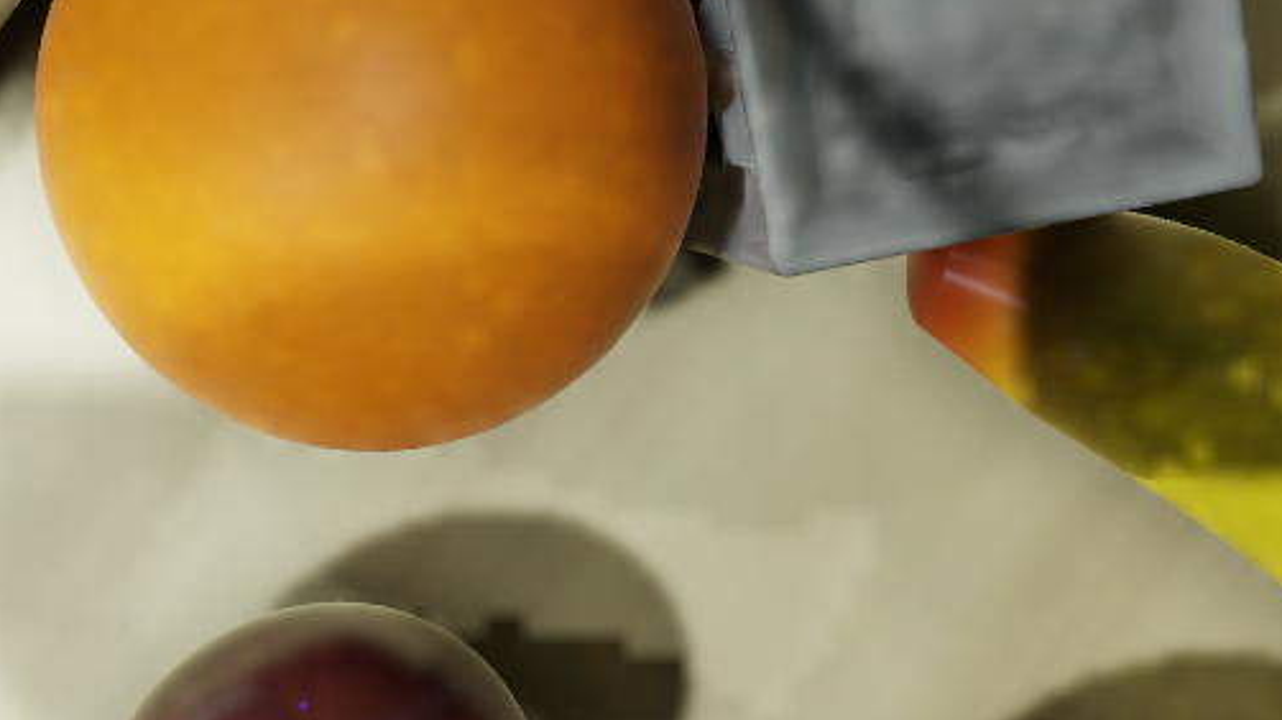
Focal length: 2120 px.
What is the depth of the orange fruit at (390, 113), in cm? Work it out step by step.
Real size ≈ 6.7 cm
Opposite edges: (36, 113), (706, 113)
Size in the image = 706 - 36 = 670 px
Depth = focal length × real size / size in the image = 2120 × 6.7 / 670 = 21.2 cm
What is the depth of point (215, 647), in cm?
24.3
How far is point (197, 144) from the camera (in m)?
0.199
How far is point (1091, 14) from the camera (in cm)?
22.2
